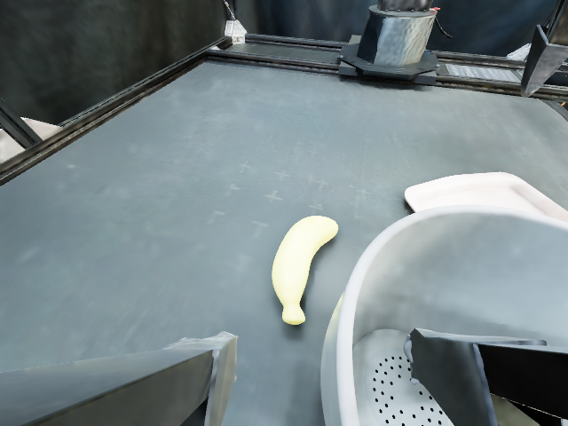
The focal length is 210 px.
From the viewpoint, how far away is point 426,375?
0.06 m

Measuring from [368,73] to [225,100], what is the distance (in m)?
0.28

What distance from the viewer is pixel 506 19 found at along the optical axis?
503 mm

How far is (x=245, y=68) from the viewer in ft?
1.63

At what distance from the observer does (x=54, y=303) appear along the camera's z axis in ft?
0.54

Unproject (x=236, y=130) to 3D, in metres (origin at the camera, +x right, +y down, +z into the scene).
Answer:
(-0.073, -0.126, 0.326)

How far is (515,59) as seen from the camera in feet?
1.62

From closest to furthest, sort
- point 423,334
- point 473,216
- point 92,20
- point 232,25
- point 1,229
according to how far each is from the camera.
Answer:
point 423,334
point 473,216
point 1,229
point 92,20
point 232,25

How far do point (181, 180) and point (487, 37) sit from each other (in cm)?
81.1

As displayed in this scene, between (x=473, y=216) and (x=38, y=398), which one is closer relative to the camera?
(x=38, y=398)

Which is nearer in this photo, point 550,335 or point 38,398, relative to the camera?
point 38,398

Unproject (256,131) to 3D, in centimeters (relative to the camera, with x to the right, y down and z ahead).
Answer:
(-4.1, -12.4, 32.5)

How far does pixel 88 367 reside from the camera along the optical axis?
0.03m

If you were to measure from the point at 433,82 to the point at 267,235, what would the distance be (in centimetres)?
45.2

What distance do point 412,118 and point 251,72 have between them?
0.35 m

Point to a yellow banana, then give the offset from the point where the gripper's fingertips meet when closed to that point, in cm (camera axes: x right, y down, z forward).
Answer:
(286, 264), offset (-1.2, -0.8, 8.0)

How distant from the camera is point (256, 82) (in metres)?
0.44

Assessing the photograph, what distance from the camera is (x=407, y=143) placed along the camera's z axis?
1.013ft
